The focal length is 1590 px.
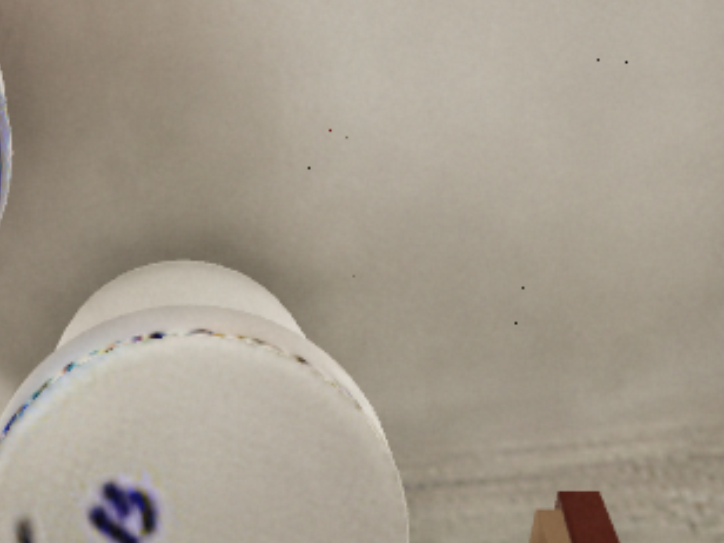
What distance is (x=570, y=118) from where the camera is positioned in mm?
204

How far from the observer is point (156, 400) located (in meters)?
0.150

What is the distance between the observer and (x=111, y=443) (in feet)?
0.493

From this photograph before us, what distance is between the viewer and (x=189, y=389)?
150 millimetres

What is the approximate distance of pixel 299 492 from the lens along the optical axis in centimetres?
15.4

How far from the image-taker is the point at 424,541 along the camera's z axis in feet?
0.690

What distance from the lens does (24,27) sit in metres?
0.193

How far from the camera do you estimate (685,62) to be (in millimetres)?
205

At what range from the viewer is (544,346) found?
0.211 metres
